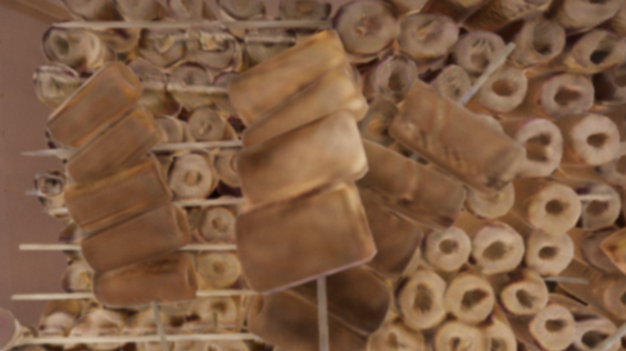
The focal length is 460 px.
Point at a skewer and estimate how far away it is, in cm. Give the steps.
Position in the image: (113, 128)
Edges: (83, 230), (174, 204)
Apparent size = √((174 − 83)² + (230 − 204)²) = 95 px
True size ≈ 3.9 cm
Depth = focal length × true size ÷ apparent size = 460 × 3.9 ÷ 95 = 18.9 cm
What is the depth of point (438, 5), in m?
0.166
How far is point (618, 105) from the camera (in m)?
0.179
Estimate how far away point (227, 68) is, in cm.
19.2
